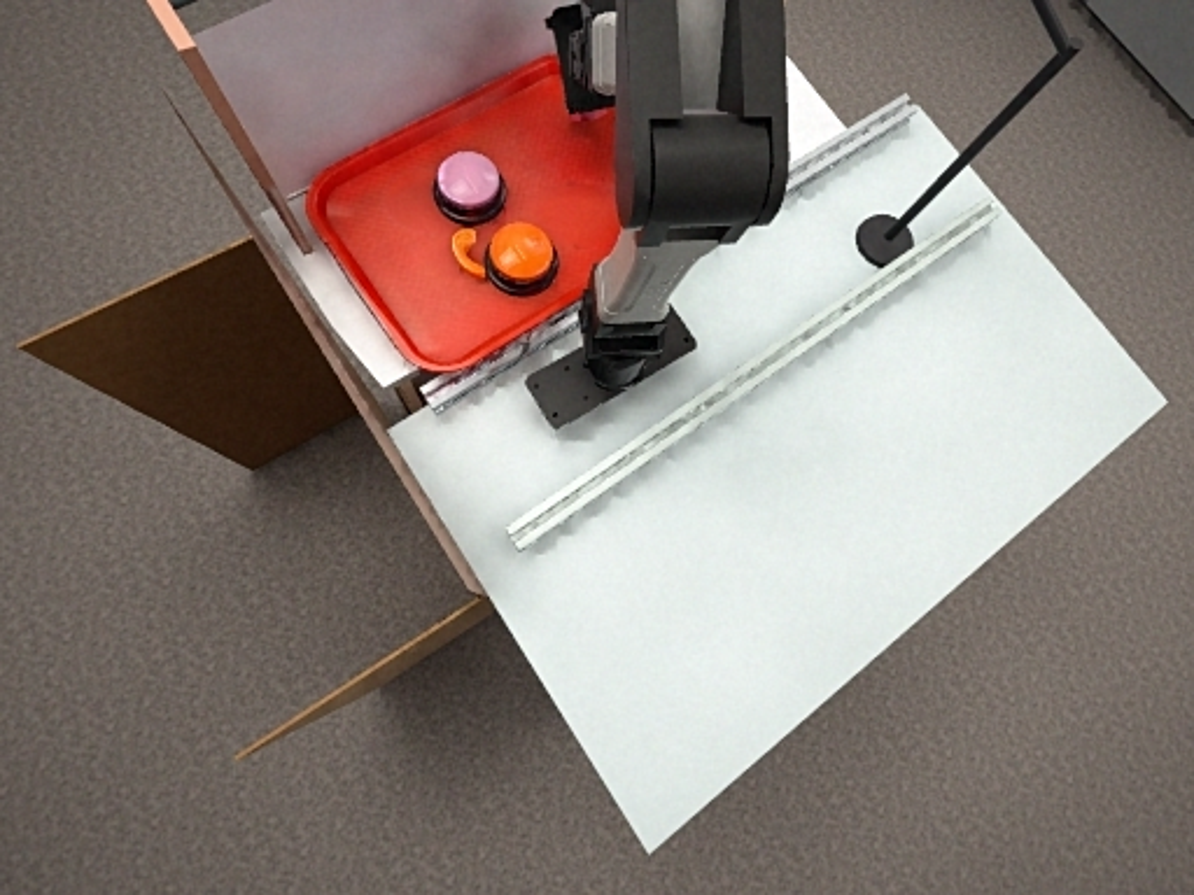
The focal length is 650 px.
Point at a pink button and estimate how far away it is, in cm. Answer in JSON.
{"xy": [476, 187], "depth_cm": 75.1}
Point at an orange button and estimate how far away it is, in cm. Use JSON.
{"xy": [514, 259], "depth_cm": 73.3}
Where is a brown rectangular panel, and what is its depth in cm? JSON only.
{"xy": [218, 376], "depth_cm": 103.2}
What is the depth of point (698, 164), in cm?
36.0
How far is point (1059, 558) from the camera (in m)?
1.563
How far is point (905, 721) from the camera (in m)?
1.429
